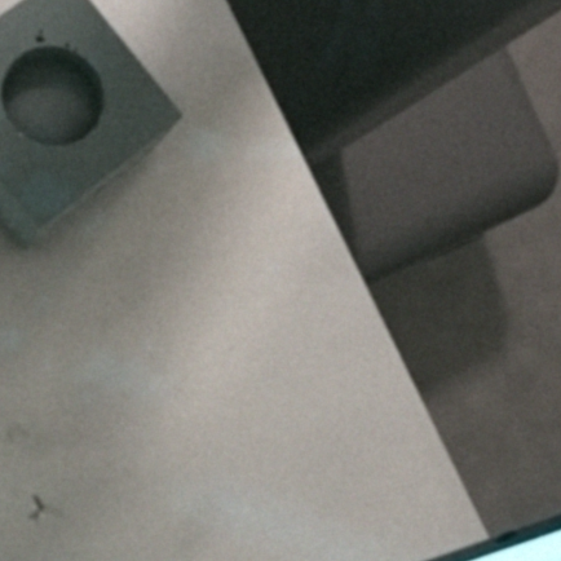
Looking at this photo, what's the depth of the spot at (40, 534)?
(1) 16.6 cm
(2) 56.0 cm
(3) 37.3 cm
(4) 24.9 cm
2

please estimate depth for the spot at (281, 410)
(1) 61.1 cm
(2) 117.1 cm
1

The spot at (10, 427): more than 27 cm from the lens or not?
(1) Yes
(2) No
1

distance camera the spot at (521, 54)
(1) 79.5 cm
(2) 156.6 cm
2

